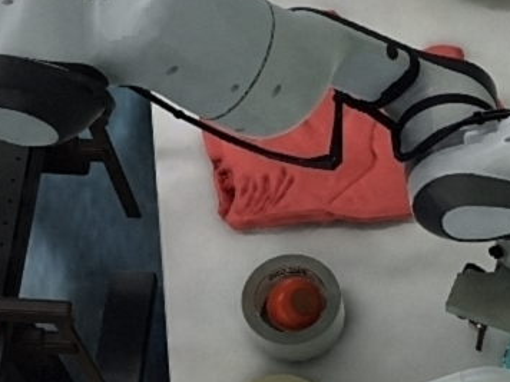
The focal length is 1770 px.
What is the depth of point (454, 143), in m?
1.573
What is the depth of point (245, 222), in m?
1.908
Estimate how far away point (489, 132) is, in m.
1.570
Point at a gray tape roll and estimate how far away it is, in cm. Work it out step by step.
Position in the image: (323, 331)
Edge pixels: (276, 256), (310, 357)
Apparent span = √((310 - 276)² + (357 - 256)²) = 107 px
Actual span ≈ 11.2 cm
Depth = focal length × actual span / apparent span = 1770 × 11.2 / 107 = 185.3 cm
